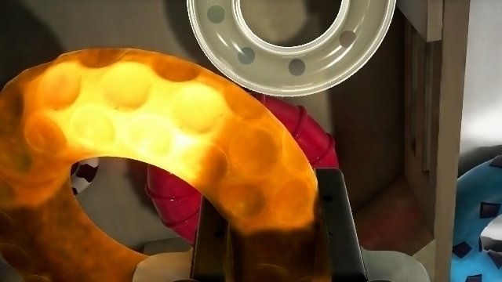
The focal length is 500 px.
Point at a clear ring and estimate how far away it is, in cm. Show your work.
Location: (265, 68)
Edges: (201, 48), (377, 48)
Span in the image = 377 - 201 = 176 px
Physical span ~ 7.2 cm
Depth = focal length * physical span / span in the image = 500 * 7.2 / 176 = 20.5 cm
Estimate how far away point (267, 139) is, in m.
0.100
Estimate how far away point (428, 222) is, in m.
0.225
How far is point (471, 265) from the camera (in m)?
0.267
